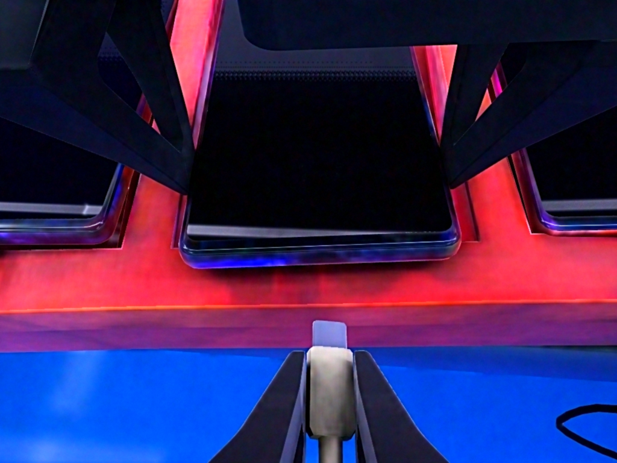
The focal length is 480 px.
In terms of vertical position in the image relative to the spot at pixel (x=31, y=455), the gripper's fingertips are further up.
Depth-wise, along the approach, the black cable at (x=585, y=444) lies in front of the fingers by 132 mm.
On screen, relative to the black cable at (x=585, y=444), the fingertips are higher.
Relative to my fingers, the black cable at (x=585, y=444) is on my right.
